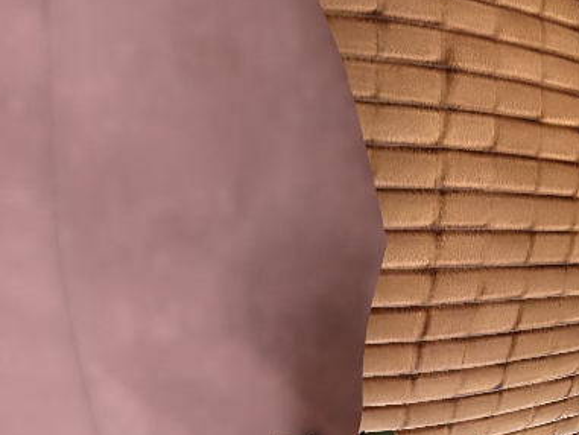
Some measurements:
Between point (98, 88) and point (442, 309), the greater distance from the camera belongs to point (442, 309).
The scene depth at point (158, 169) is 0.125 m.
The 3D distance between point (219, 201) and point (98, 88) comes to 0.074 m.
The camera's distance to point (423, 19) is greater than its distance to point (219, 201) by 0.078 m.
Looking through the camera, point (230, 259) is about 0.112 m away.
The scene depth at point (341, 393) is 0.090 m.
